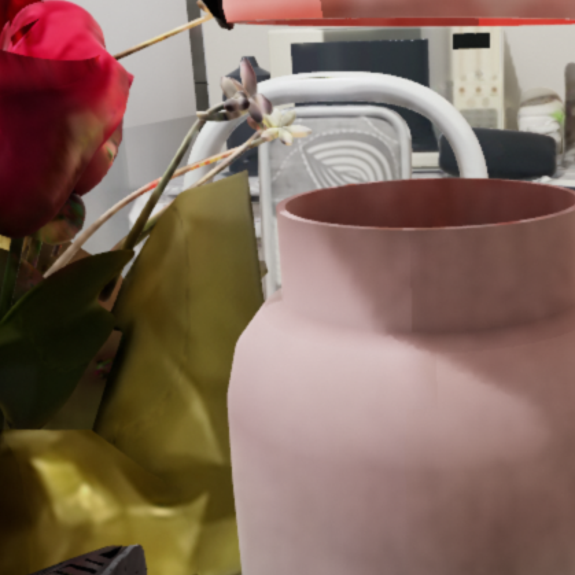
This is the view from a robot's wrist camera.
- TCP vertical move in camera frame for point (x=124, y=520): Down.
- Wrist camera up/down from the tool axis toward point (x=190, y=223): Up.
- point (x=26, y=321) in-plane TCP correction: Left 11.5 centimeters, up 1.0 centimeters.
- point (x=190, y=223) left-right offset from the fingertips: Left 6.2 centimeters.
